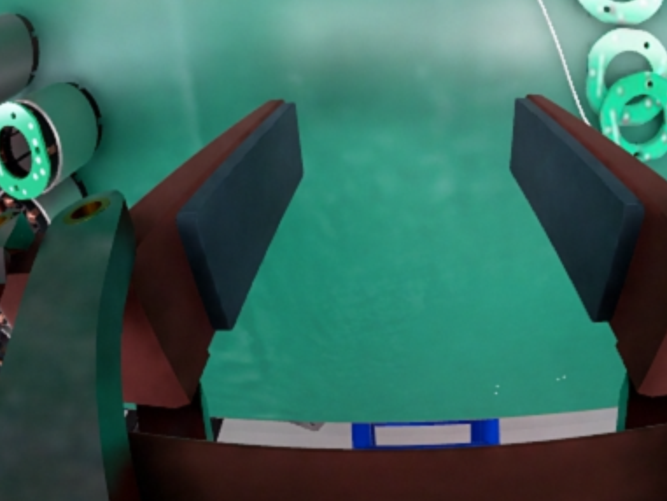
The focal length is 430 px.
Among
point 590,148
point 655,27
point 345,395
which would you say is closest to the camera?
point 590,148

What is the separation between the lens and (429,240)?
19.9 centimetres

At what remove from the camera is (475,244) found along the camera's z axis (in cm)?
19.6

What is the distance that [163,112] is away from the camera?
18.1cm

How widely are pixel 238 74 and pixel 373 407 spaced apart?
213mm

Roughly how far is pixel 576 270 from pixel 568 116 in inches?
1.36

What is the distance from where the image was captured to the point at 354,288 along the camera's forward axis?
8.63 inches

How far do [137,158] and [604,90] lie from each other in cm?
21.1

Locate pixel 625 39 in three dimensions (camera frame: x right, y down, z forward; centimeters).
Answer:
(11.2, -8.8, 13.1)

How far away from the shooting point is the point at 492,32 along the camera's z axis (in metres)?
0.145

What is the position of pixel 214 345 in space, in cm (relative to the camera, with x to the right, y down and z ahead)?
(-7.4, 5.7, 25.7)

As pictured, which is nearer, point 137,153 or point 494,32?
point 494,32

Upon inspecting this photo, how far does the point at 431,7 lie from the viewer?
0.472 ft

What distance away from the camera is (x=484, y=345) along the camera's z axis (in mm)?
230

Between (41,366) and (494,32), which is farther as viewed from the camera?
(494,32)

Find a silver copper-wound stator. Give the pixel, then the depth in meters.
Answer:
[58, 127], 0.154 meters

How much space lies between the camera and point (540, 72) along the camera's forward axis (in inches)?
5.88

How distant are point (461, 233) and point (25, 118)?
0.197 metres
